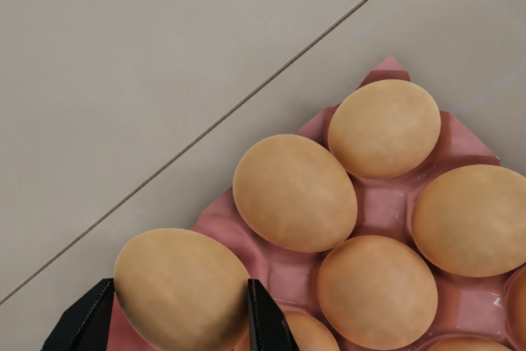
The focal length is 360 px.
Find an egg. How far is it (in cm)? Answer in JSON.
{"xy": [205, 288], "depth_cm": 11.0}
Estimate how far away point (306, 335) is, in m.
0.125
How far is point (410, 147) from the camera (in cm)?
12.9
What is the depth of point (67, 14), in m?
0.241
